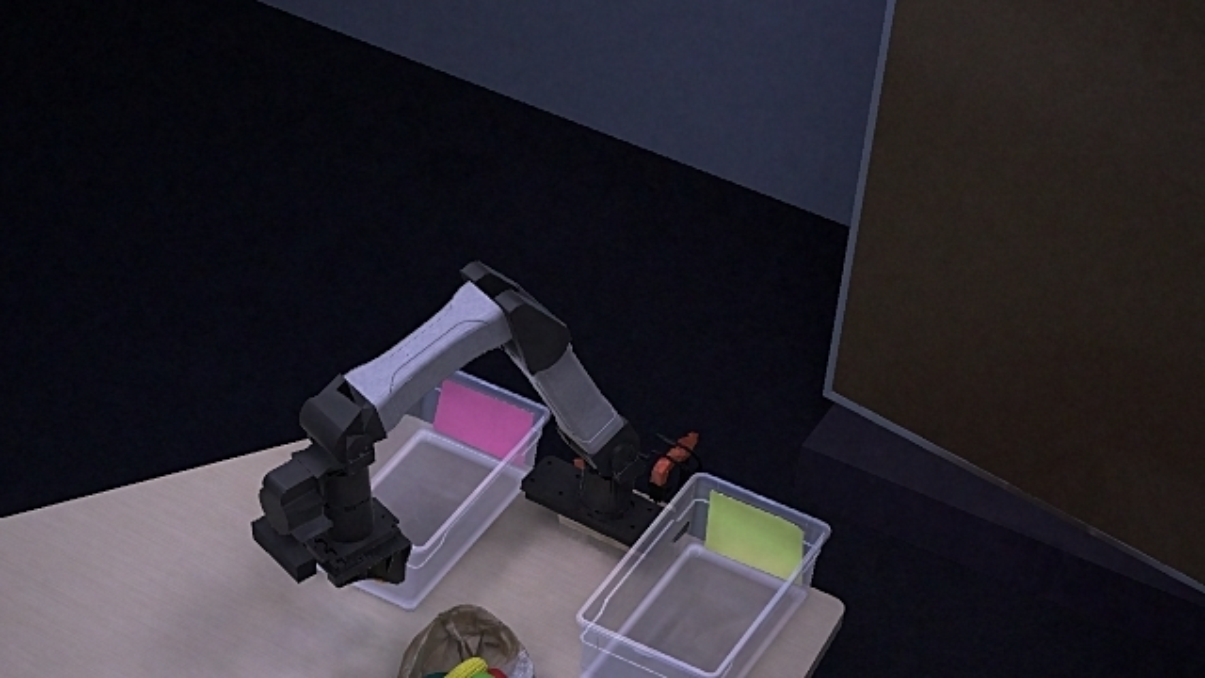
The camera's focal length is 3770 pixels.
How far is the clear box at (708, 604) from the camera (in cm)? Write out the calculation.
Physical size ≈ 19.5 cm
Edges: (633, 546), (766, 649)
Size in pixels = √((766 − 633)² + (649 − 546)²) = 168 px
Distance from the camera = focal length × physical size ÷ size in pixels = 3770 × 19.5 ÷ 168 = 437.6 cm
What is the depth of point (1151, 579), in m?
5.55
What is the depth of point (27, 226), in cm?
609.3
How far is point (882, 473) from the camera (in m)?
5.68
